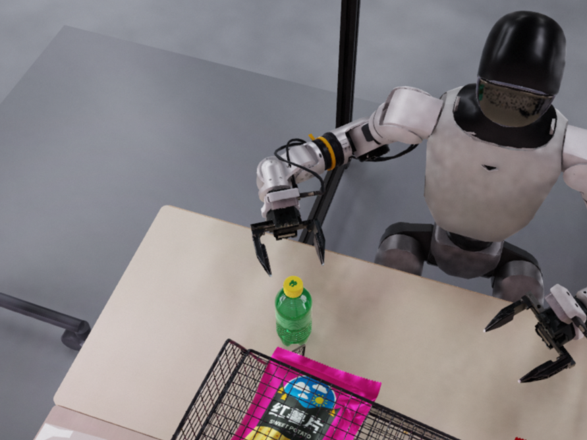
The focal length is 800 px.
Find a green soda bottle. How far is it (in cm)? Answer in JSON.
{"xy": [292, 315], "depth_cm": 121.7}
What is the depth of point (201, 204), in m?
2.44
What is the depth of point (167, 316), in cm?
133.5
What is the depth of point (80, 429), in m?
1.21
